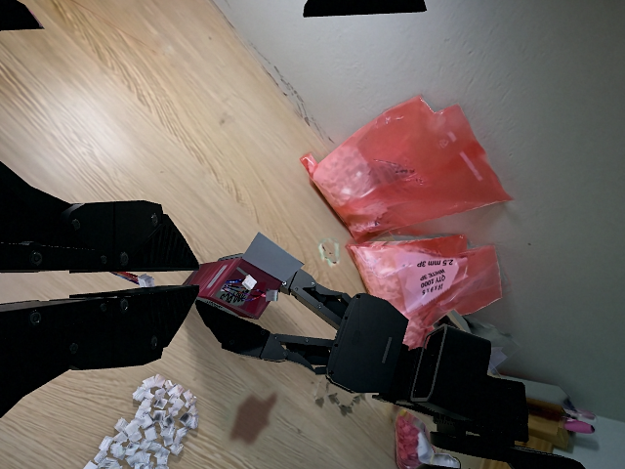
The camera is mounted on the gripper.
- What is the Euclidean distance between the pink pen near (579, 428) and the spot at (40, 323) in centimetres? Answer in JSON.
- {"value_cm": 78.2}
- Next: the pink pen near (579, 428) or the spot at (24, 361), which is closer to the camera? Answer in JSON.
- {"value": "spot at (24, 361)"}
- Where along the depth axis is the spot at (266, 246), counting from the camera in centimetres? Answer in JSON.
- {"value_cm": 27.7}
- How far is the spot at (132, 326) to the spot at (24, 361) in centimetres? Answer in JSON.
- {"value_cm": 4.0}
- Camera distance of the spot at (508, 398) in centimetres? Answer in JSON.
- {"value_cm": 27.5}
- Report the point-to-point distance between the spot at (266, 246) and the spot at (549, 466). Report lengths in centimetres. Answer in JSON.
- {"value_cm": 26.8}
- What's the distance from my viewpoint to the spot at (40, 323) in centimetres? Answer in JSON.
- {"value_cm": 9.3}
